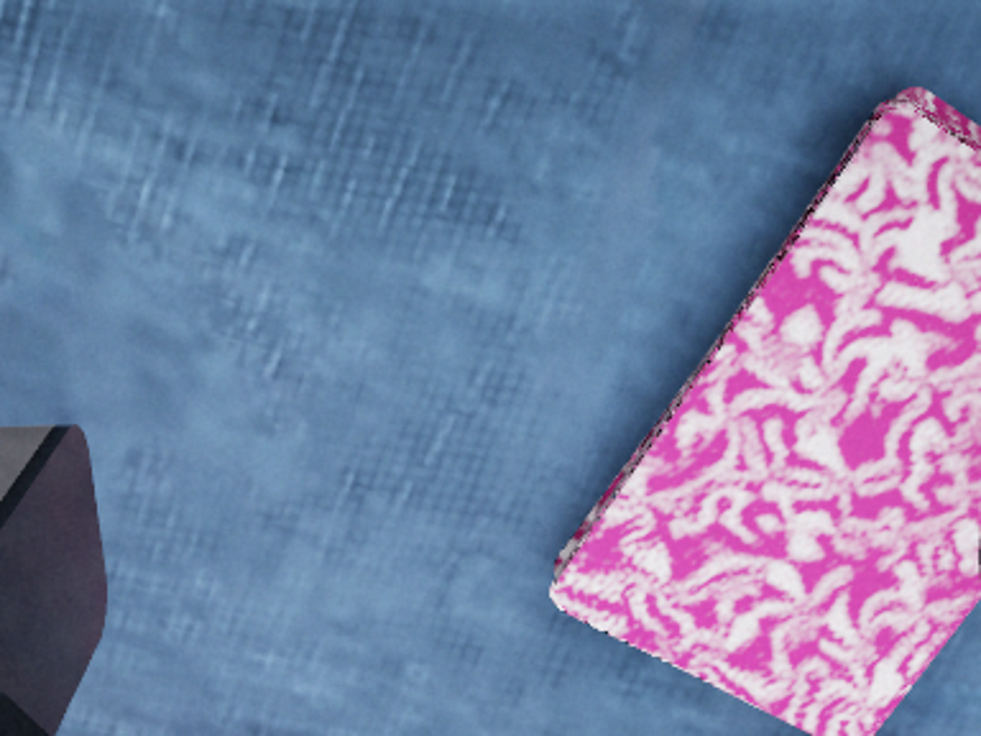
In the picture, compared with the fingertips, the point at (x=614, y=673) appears lower.
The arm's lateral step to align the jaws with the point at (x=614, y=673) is 0.011 meters to the right.
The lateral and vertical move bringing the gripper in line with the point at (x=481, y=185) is 0.008 meters to the left and 0.012 meters up.
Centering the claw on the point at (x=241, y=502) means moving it 0.044 meters to the left and 0.035 meters down.
